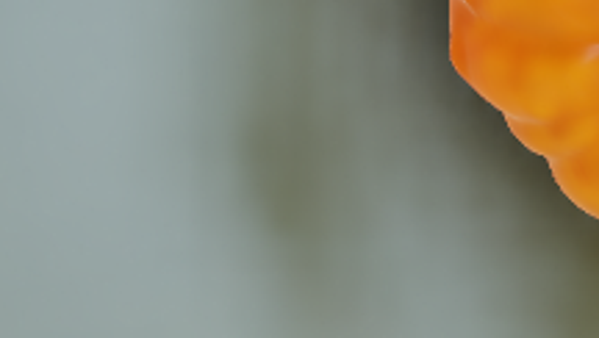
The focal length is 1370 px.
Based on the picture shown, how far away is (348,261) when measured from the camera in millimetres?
237

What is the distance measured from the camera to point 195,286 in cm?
24.2

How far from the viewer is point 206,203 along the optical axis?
0.235 metres

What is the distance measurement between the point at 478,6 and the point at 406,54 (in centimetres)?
3.8

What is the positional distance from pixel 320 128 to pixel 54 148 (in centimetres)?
4.5

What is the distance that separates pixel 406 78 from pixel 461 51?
0.097 ft

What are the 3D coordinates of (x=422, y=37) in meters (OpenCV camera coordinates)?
(0.020, -0.021, 0.219)

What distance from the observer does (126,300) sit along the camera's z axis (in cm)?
24.4

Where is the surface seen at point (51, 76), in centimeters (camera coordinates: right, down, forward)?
(-4.0, -1.5, 22.7)

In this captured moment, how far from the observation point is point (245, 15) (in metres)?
0.220

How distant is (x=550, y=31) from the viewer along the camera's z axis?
17.4cm

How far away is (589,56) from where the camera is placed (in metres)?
0.173

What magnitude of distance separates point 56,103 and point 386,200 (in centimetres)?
5.7

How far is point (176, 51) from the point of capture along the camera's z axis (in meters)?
0.224

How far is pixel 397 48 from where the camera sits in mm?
220

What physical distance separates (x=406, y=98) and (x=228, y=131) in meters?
0.030

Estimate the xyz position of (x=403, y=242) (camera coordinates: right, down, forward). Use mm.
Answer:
(18, 13, 235)
